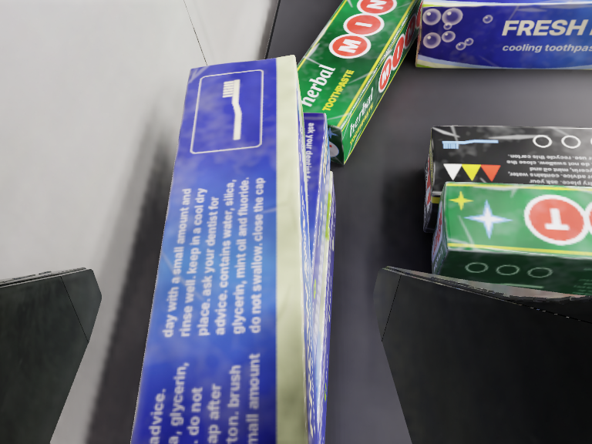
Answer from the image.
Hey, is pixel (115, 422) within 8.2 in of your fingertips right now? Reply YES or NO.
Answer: YES
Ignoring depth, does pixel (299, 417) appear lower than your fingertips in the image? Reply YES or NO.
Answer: YES
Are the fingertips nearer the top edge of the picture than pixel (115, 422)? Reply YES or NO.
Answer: YES
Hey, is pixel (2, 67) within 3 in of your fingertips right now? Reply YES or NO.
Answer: NO
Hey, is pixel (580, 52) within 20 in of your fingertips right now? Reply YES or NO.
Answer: YES
